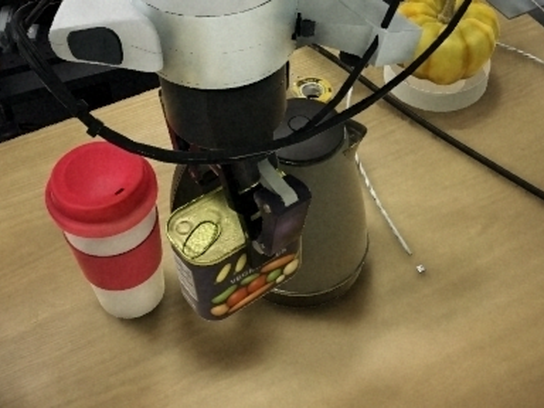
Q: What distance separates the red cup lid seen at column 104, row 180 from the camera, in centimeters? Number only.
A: 63.1
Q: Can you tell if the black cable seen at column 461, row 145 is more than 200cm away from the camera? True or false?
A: false
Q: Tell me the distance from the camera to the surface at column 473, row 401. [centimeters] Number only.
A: 68.5
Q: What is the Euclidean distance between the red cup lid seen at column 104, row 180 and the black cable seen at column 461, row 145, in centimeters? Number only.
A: 44.0
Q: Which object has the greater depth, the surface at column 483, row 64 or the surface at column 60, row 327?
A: surface at column 483, row 64
